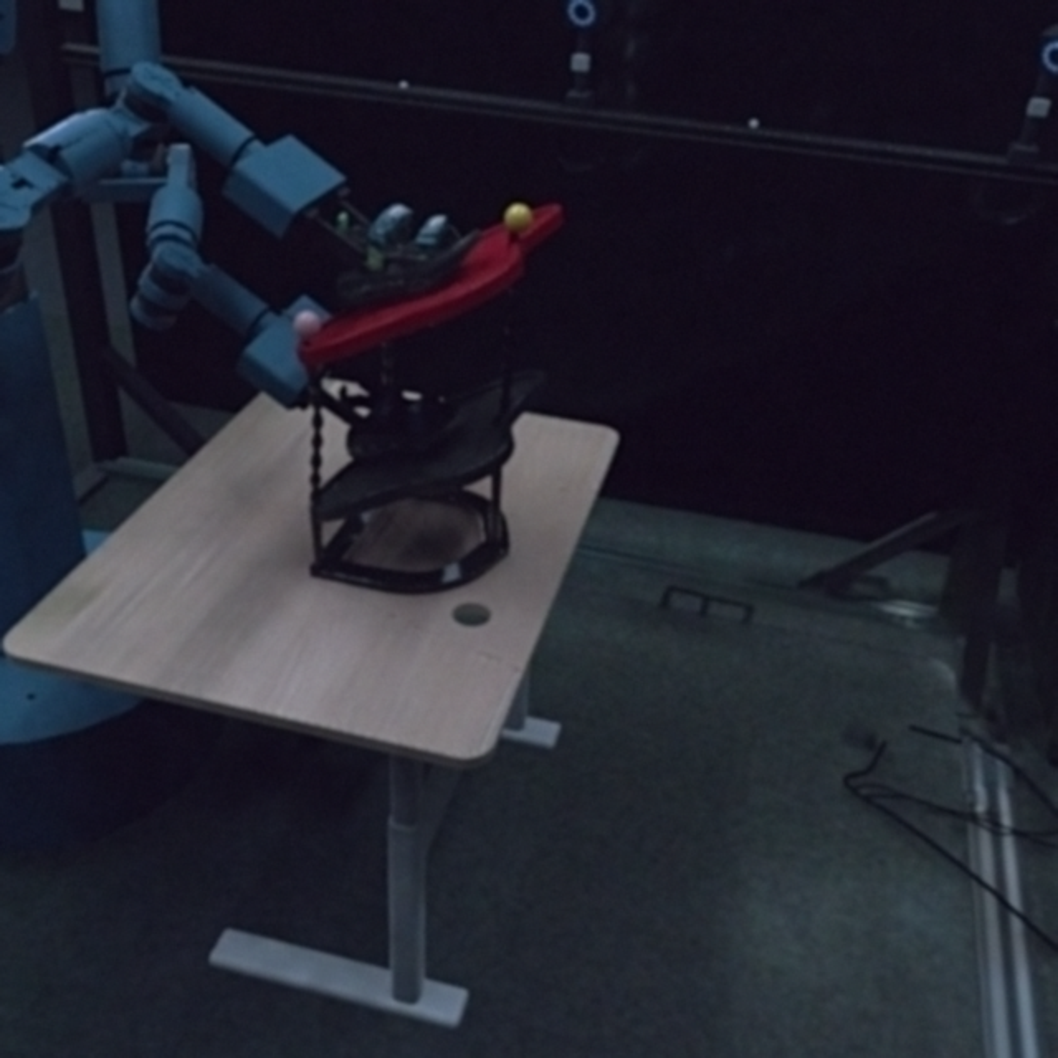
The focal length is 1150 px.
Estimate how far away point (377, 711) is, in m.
1.27
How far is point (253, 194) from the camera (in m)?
1.27
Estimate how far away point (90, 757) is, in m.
1.72
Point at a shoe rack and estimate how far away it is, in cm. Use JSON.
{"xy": [333, 343], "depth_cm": 127.9}
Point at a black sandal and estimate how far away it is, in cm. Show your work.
Pixel: (410, 271)
Opposite edges: (400, 206), (414, 292)
Span in pixels = √((414 - 400)² + (292 - 206)²) = 87 px
True span ≈ 10.3 cm
Depth = focal length · true span / span in pixels = 1150 · 10.3 / 87 = 136.1 cm
